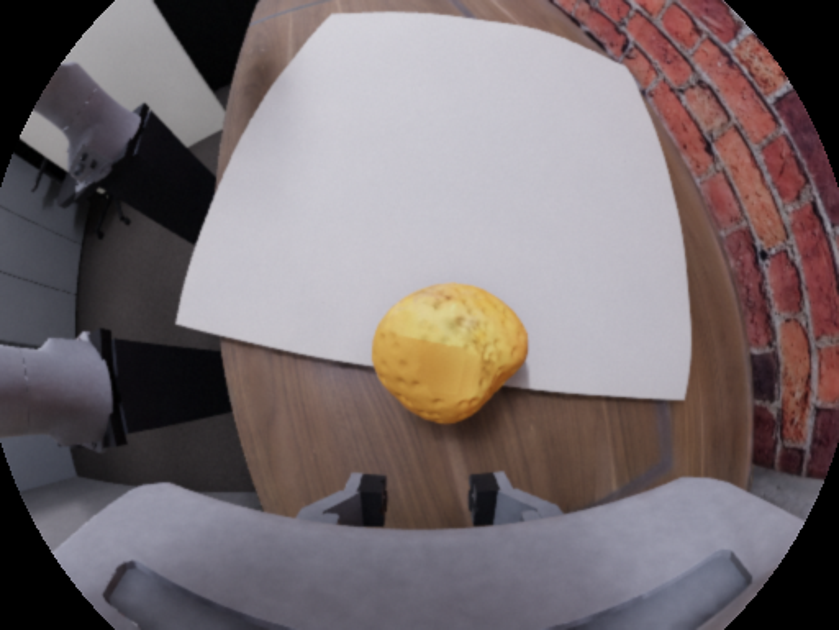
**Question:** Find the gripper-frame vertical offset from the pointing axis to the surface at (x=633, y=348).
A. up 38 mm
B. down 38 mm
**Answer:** A. up 38 mm

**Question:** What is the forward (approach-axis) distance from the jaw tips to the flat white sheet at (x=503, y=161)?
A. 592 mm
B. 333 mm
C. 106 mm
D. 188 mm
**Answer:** D. 188 mm

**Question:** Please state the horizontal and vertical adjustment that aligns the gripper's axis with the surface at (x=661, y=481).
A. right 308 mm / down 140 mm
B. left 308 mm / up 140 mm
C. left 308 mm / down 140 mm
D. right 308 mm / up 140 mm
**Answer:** A. right 308 mm / down 140 mm

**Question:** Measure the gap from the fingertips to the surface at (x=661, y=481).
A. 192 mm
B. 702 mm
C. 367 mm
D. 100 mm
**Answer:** C. 367 mm

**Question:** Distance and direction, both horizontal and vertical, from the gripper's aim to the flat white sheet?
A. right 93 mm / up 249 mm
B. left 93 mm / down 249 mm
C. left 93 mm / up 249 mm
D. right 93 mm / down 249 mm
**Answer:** A. right 93 mm / up 249 mm

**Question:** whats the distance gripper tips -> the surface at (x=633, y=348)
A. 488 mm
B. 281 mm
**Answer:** B. 281 mm

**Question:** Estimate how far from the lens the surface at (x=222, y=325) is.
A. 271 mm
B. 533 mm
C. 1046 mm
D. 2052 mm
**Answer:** A. 271 mm

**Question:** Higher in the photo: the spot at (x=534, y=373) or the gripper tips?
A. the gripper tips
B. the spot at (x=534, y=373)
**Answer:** B. the spot at (x=534, y=373)

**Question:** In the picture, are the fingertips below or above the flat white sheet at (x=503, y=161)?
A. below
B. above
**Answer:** A. below

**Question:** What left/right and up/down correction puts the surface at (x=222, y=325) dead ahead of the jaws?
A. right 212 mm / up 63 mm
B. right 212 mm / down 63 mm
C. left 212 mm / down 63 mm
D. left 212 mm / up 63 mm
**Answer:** D. left 212 mm / up 63 mm

